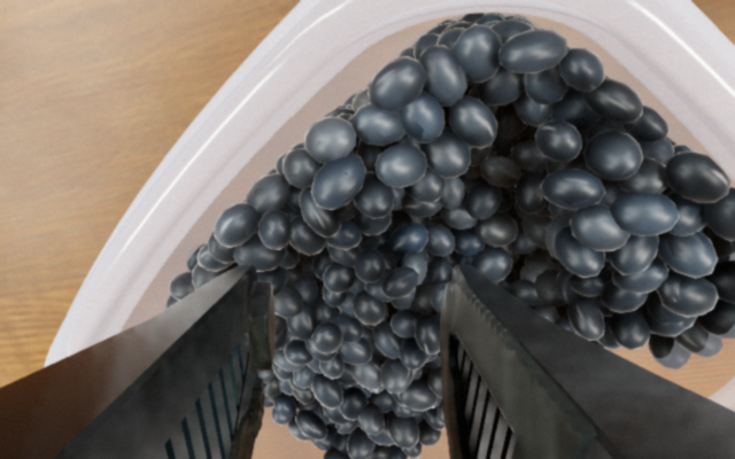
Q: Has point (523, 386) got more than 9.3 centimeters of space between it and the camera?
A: no
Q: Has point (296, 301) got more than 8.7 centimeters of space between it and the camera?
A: yes
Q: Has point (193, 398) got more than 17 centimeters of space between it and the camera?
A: no
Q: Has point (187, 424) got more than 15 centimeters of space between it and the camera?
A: no
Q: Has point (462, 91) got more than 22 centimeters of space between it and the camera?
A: no
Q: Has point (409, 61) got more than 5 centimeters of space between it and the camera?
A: yes
